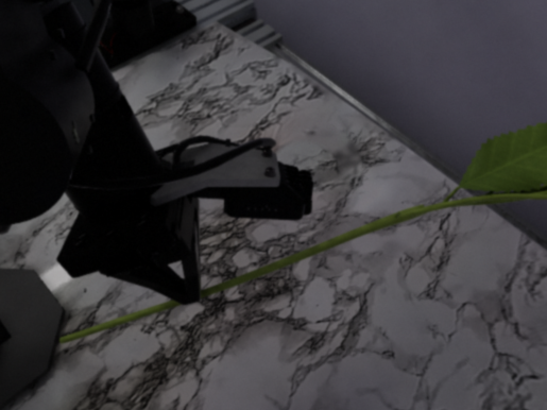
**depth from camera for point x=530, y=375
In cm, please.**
about 44.4 cm

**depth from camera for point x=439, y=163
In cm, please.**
about 64.4 cm

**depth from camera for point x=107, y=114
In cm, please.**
about 21.4 cm

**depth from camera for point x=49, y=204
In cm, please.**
about 14.8 cm

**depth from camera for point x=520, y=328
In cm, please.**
about 47.1 cm

